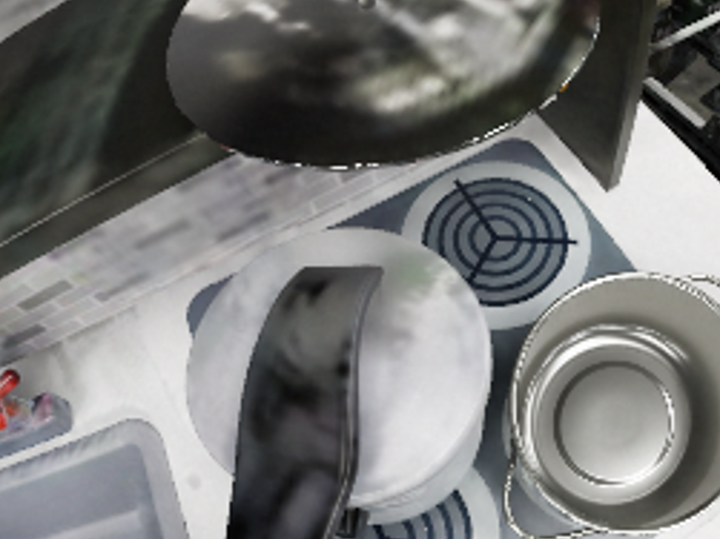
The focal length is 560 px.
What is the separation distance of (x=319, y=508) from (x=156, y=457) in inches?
6.59

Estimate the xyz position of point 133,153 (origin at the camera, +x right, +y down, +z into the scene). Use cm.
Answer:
(-5.6, -2.8, 12.9)

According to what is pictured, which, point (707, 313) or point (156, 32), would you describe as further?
point (707, 313)

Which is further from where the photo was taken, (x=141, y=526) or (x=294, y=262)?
(x=141, y=526)

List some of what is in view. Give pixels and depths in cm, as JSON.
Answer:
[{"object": "metal pot lid", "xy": [400, 21], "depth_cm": 11.8}, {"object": "toy cooker", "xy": [368, 377], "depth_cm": 20.7}]

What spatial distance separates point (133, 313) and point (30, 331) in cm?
7.8

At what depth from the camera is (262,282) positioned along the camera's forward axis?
0.240 metres

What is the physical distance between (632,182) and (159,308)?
0.324 metres

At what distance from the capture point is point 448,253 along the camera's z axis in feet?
1.105

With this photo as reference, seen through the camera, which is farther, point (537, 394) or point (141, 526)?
point (141, 526)

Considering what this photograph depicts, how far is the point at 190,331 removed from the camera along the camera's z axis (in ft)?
1.139

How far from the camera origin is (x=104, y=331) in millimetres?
361

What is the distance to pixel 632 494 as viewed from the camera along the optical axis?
0.248 m

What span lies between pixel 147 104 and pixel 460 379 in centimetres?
14.1

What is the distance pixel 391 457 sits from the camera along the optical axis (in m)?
0.191

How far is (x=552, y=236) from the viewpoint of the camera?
1.073 feet

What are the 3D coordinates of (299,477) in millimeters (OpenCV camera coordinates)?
(-20, 74, 190)

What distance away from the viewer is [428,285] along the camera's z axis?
223mm
